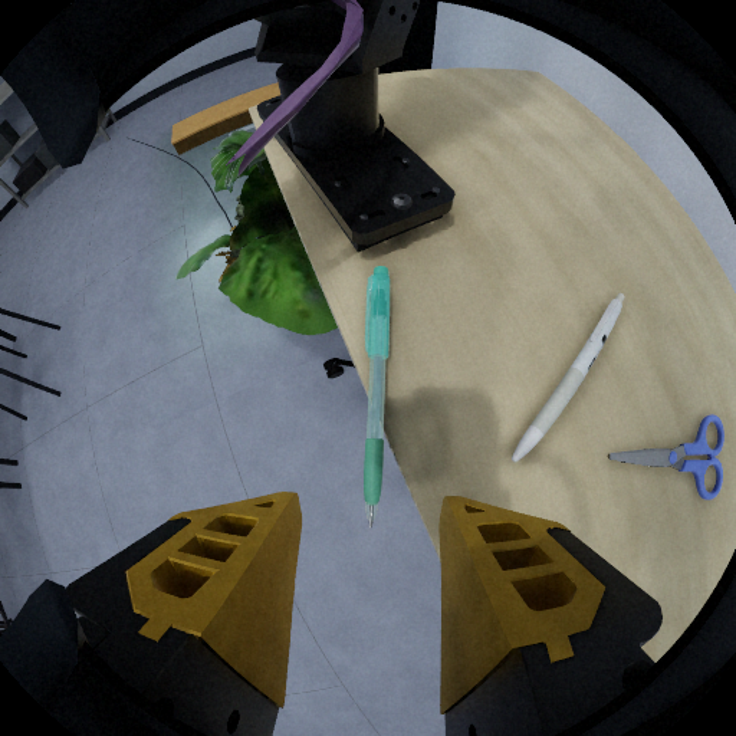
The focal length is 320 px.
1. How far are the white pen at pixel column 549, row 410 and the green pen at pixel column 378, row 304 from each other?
4.2 inches
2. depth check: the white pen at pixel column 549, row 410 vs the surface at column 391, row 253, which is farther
The surface at column 391, row 253
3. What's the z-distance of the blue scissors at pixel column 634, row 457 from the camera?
5.7 inches
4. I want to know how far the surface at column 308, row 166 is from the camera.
7.0 inches
